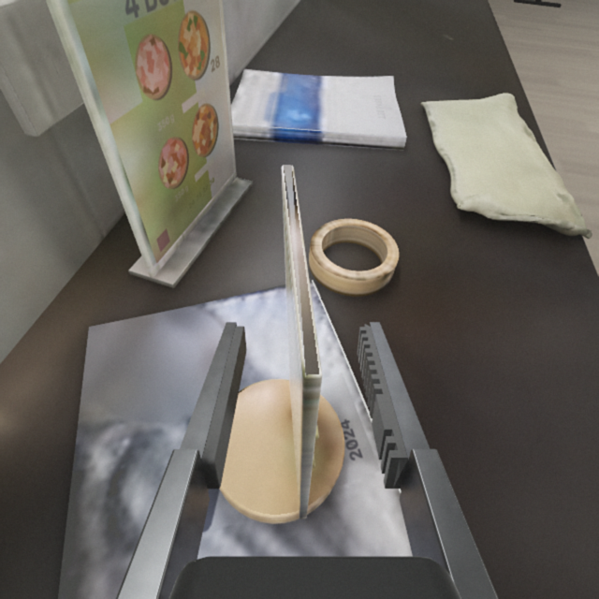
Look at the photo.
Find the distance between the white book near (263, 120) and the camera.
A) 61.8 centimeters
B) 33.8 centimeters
A
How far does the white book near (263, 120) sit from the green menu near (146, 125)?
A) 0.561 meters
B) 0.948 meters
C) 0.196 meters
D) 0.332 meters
D
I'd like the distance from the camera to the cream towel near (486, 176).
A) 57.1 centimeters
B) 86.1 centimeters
A
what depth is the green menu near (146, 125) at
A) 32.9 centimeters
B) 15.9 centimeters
A
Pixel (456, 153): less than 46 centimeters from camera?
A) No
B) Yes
A
